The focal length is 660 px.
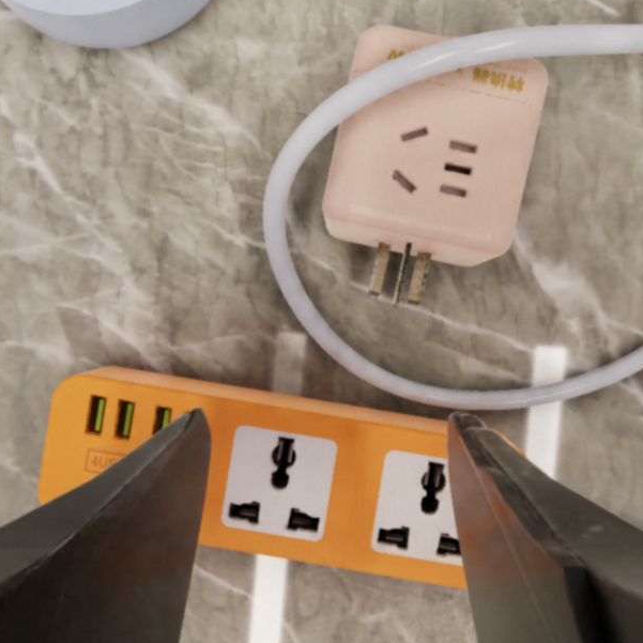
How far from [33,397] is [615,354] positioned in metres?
0.218

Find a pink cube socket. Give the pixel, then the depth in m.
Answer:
(437, 169), 0.186 m

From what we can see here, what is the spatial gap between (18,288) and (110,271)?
35 millimetres

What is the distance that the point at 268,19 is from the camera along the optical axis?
246 mm

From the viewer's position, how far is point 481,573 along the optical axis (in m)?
0.113

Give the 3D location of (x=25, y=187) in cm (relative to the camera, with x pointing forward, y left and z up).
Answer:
(25.0, 11.1, 5.0)

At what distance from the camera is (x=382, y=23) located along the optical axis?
245 mm

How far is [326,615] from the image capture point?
0.810 feet

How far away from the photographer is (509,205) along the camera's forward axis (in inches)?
7.36

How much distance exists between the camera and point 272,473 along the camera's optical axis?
21.6 cm

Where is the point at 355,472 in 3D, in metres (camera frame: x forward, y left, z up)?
(0.215, -0.011, -0.049)

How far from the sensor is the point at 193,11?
0.241m

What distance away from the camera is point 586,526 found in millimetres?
84

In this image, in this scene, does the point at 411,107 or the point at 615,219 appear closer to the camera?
the point at 411,107

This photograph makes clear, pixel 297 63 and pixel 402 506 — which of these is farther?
pixel 297 63

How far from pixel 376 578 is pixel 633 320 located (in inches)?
5.35

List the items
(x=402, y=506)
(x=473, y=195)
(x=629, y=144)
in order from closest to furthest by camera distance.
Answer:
(x=473, y=195)
(x=402, y=506)
(x=629, y=144)

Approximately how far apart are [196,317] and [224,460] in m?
0.059
